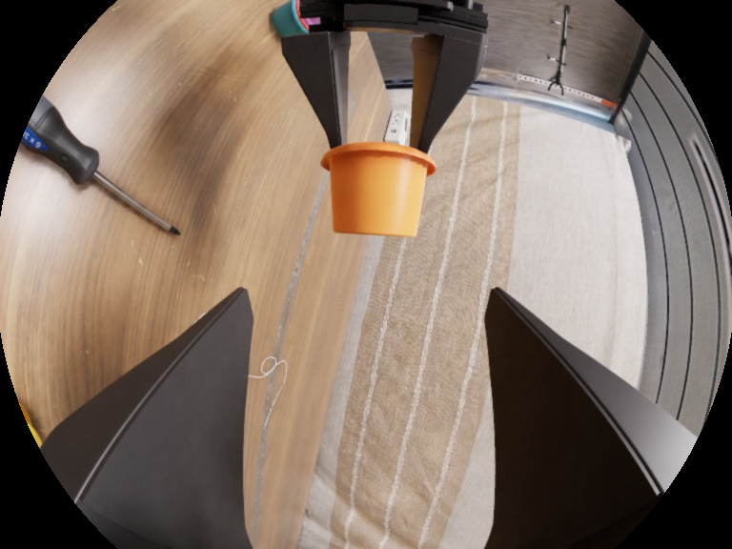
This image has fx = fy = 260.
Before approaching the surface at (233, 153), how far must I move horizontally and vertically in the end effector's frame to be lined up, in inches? left by 5.8 / up by 2.6
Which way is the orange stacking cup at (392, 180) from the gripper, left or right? right
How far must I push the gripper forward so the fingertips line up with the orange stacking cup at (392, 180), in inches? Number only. 2.0
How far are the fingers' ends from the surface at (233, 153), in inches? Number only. 10.3
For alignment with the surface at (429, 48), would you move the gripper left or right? right
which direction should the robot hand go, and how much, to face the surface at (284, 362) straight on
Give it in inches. left by 5.4 / down by 9.9
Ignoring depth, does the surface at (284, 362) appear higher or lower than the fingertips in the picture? lower
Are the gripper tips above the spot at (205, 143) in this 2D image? no
